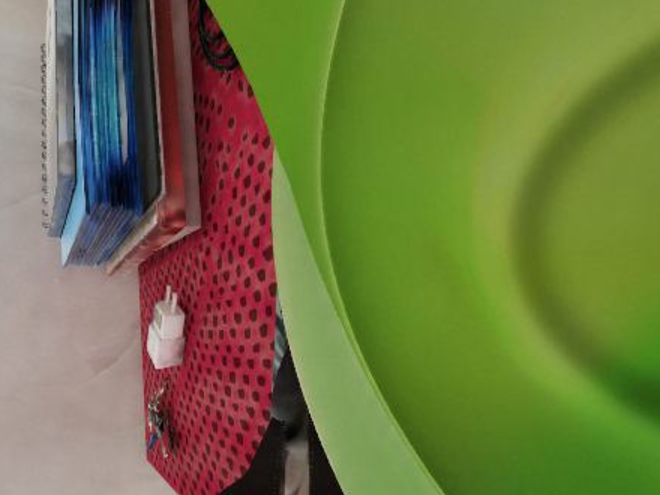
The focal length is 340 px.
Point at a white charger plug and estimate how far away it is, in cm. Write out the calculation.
Pixel: (173, 345)
Edges: (166, 285), (166, 367)
Apparent size = 367 - 285 = 82 px
Physical size: about 7.1 cm
Distance from the camera = focal length * physical size / apparent size = 340 * 7.1 / 82 = 29.4 cm
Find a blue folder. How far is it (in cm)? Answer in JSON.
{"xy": [81, 150], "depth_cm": 22.6}
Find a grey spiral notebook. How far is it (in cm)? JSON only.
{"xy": [63, 192], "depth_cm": 25.6}
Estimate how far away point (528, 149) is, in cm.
8.3
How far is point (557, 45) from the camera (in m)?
0.061
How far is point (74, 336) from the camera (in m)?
0.432
